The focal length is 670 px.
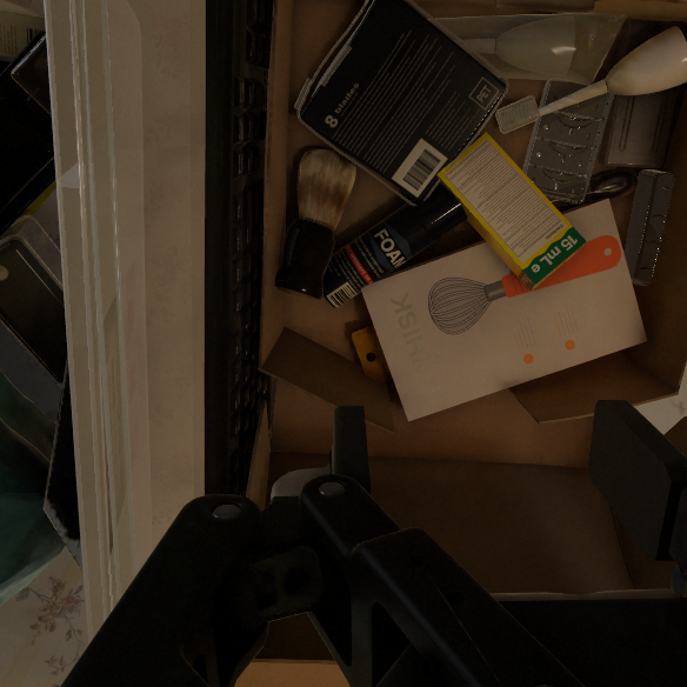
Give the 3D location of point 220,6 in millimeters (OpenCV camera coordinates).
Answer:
(-63, -172, 355)

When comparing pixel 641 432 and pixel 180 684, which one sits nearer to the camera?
pixel 180 684

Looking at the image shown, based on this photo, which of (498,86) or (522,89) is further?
(522,89)

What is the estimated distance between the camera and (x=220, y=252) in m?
0.396

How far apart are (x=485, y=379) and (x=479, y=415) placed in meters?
0.052

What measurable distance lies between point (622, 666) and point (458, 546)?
1.413 ft

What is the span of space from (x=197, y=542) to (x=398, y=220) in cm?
41.0

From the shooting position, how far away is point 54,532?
0.398m

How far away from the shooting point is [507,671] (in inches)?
2.89

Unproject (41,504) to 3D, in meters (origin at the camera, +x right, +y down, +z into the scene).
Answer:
(-0.170, 0.090, 0.376)

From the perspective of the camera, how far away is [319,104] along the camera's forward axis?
1.530 feet

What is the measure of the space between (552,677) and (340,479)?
0.056m

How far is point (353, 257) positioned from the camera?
0.496 metres

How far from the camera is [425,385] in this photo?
517mm

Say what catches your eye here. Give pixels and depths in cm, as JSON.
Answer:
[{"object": "shaving brush", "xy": [319, 186], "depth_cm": 48.7}, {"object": "white cardboard carton", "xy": [425, 337], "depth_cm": 51.1}]

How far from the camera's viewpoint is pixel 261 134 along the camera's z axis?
46.0cm

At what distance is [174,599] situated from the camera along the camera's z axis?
0.092 meters

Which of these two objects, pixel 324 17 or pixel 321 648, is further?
pixel 324 17
